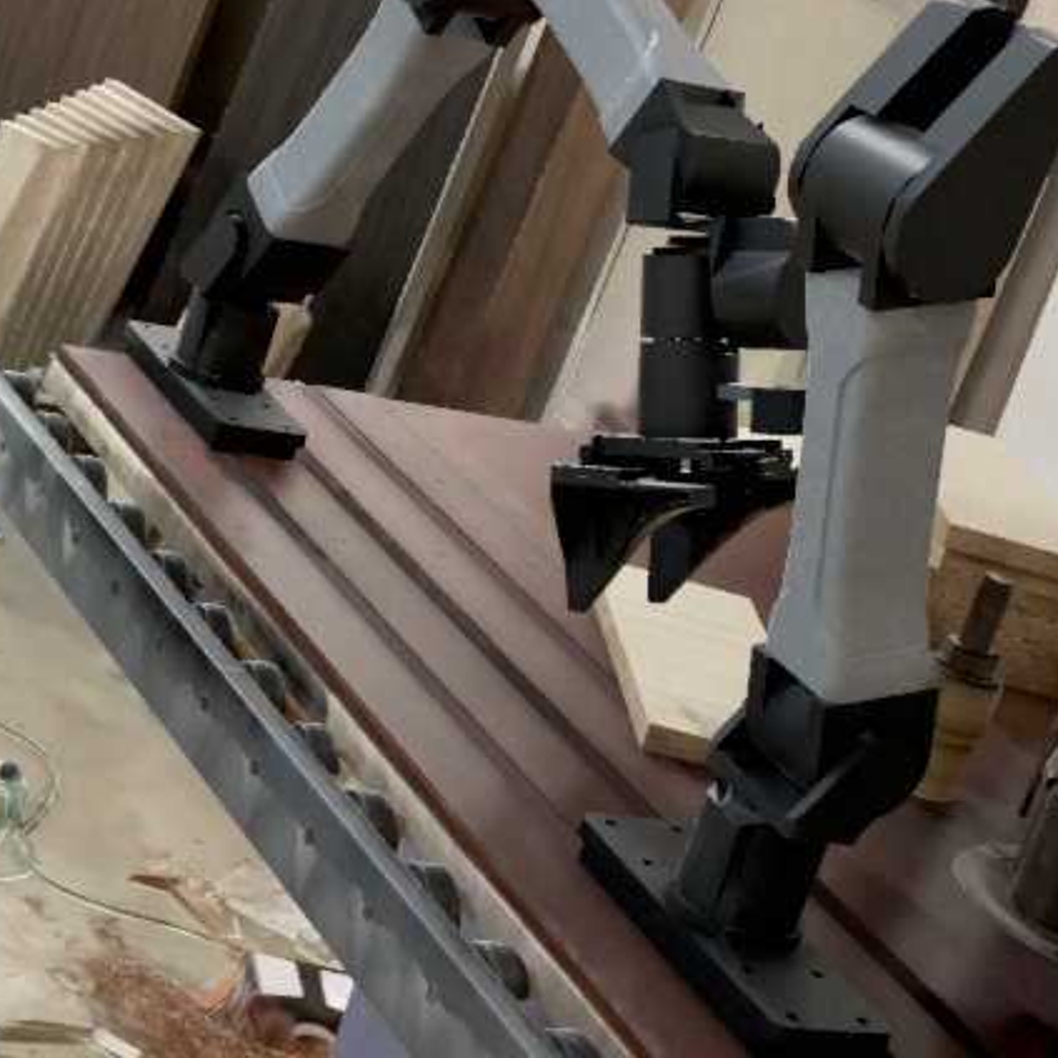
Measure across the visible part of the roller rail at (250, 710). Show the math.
Physical size ≈ 7.0 cm
Edges: (190, 762), (284, 683)
Size in pixels = √((284 − 190)² + (762 − 683)²) = 123 px
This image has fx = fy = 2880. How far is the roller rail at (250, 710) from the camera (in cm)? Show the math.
Distance = focal length × physical size / size in pixels = 2880 × 7.0 / 123 = 163.9 cm
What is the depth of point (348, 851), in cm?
146.4
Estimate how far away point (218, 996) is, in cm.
325.3
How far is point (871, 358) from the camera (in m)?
1.255
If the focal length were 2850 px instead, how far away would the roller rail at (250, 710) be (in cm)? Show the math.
Distance = focal length × physical size / size in pixels = 2850 × 7.0 / 123 = 162.2 cm
